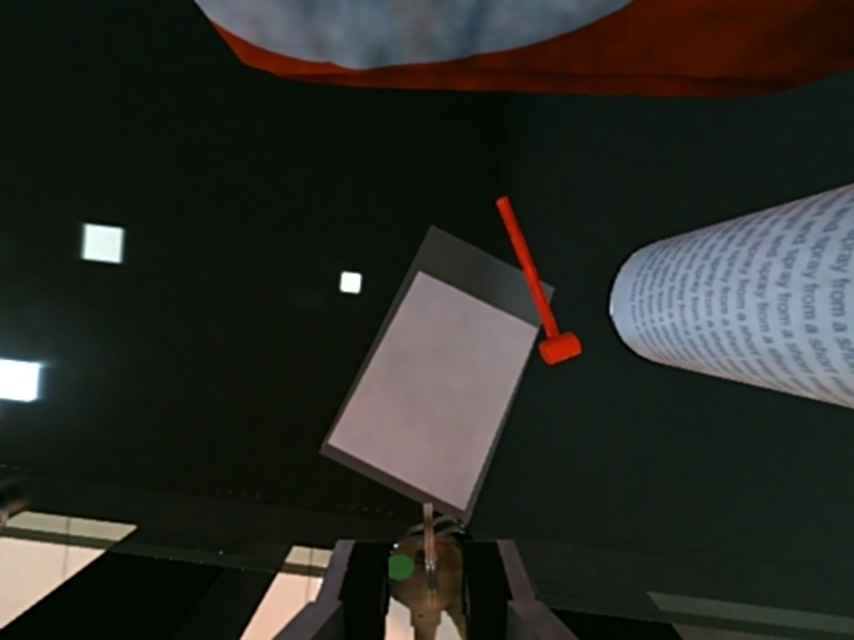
three-part fingertip move to the card at x=457, y=315:
right 1.3cm / up 6.6cm / forward 4.1cm
